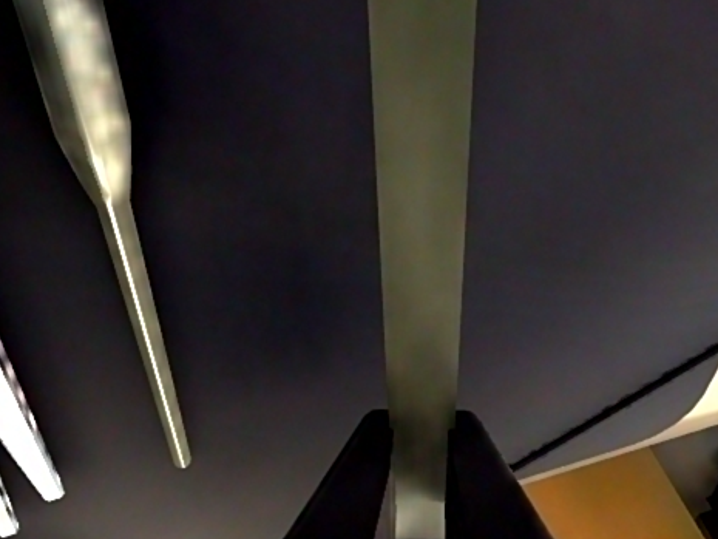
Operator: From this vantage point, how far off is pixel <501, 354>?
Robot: 18.9 cm
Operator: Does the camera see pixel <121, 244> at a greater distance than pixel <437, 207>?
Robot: Yes
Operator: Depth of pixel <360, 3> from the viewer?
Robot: 11.8 cm
